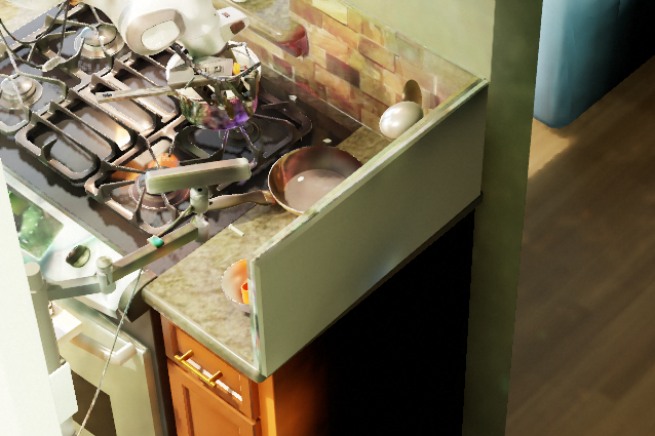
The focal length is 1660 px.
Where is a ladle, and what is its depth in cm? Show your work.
Location: (399, 117)
Edge pixels: (382, 132), (417, 103)
Apparent size = √((417 - 382)² + (132 - 103)²) = 45 px
Real size ≈ 8.5 cm
Distance = focal length × real size / apparent size = 1660 × 8.5 / 45 = 313.6 cm
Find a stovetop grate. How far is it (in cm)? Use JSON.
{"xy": [89, 98], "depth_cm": 352.9}
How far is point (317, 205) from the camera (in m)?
2.94
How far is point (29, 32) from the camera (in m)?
3.72
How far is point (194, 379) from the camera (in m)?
3.32
